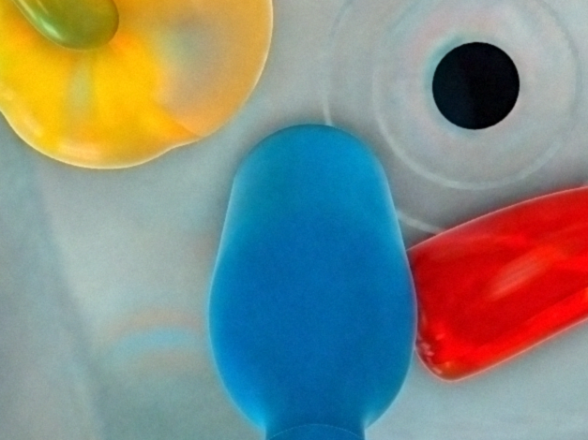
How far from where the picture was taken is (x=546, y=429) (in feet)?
0.74

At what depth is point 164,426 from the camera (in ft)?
0.75

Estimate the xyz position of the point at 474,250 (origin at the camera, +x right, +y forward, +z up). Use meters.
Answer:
(0.034, 0.190, -0.006)

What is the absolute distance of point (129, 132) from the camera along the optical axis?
0.14 meters

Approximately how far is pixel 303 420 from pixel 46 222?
11.1 cm

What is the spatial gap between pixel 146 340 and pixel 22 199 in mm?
41

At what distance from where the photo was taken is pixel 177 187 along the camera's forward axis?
210mm

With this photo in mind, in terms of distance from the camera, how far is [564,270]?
188 millimetres

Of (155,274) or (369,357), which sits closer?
(369,357)

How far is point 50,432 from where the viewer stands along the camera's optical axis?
0.21 metres

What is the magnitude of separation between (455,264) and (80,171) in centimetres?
7.8

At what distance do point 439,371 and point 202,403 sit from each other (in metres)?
0.06

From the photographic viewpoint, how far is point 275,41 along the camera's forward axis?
7.86 inches

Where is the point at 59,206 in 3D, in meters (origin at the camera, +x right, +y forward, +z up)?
(-0.049, 0.211, 0.003)

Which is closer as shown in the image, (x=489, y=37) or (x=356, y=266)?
(x=356, y=266)

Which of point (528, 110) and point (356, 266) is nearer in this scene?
point (356, 266)

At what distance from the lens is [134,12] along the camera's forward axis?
138mm
